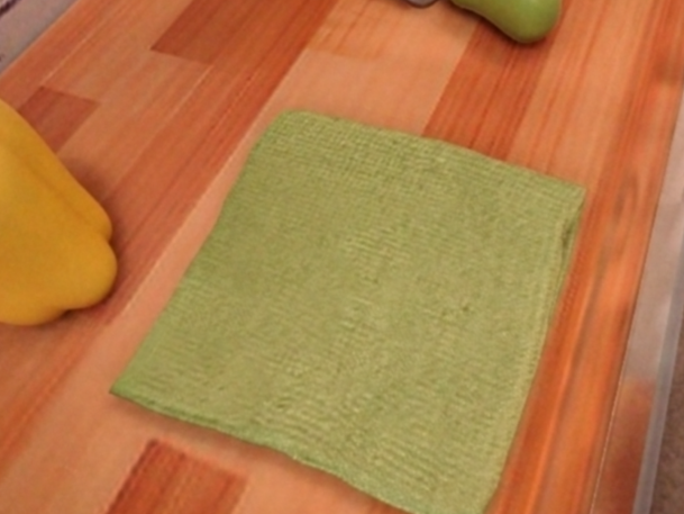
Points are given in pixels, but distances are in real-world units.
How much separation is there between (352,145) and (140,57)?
0.344ft

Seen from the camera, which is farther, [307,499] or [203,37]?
[203,37]

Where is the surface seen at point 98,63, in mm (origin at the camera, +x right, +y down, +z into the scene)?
(-91, -73, 221)

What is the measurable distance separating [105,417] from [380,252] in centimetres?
8.6

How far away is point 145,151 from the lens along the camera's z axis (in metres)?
0.19

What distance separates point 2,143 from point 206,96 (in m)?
0.08

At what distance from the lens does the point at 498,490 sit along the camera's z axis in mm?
105

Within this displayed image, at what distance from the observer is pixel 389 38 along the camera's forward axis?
19.9cm

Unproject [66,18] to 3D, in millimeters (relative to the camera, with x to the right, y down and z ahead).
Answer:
(-110, -96, 241)

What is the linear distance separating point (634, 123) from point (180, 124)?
159 mm

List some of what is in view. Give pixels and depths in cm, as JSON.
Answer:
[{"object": "green cloth", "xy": [370, 262], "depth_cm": 14.0}]

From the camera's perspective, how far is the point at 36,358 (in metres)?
0.15

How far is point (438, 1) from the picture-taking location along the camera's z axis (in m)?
0.21

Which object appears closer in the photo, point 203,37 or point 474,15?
point 474,15

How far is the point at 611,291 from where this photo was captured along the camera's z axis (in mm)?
125

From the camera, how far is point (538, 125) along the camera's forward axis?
16.2 centimetres

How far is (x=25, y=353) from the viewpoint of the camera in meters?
0.15

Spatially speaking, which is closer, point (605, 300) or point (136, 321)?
point (605, 300)
